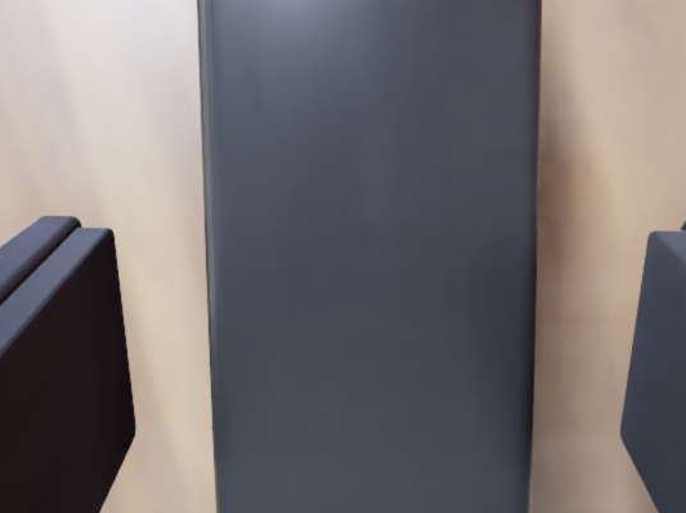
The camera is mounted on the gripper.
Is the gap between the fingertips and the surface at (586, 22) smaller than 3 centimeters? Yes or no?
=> no
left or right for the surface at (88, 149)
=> left
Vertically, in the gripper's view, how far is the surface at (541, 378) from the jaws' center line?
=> 2.6 centimeters down
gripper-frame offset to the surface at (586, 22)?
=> 3.0 centimeters right / 2.4 centimeters up / 4.9 centimeters forward
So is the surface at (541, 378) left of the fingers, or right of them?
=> right
